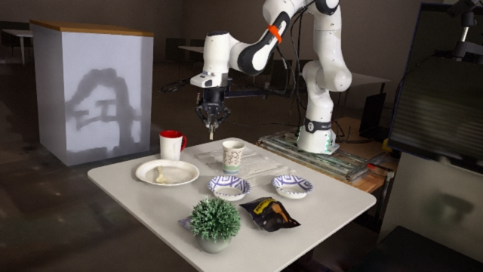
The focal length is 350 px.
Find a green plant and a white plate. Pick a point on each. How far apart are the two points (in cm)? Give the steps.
Green plant: at (207, 221), depth ≈ 84.5 cm
White plate: at (149, 173), depth ≈ 126.2 cm
Offset across the image ≈ 26.0 cm
Depth offset = 126.2 - 84.5 = 41.7 cm
Straight-line distance = √(offset across the image² + depth offset²) = √(26.0² + 41.7²) = 49.1 cm
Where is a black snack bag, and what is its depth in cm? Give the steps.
Pixel: (272, 210)
Edge pixels: (257, 226), (281, 204)
Size in the image = √((281 - 257)² + (226 - 204)²) = 33 px
True size ≈ 9.8 cm
Depth = focal length · true size / size in the image = 350 · 9.8 / 33 = 103.9 cm
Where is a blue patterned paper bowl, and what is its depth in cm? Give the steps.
Pixel: (227, 187)
Edge pixels: (209, 188), (251, 188)
Size in the image = 251 - 209 = 42 px
True size ≈ 14.2 cm
Depth = focal length · true size / size in the image = 350 · 14.2 / 42 = 118.3 cm
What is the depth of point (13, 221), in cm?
210.8
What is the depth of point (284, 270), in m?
1.965
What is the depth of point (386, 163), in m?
1.692
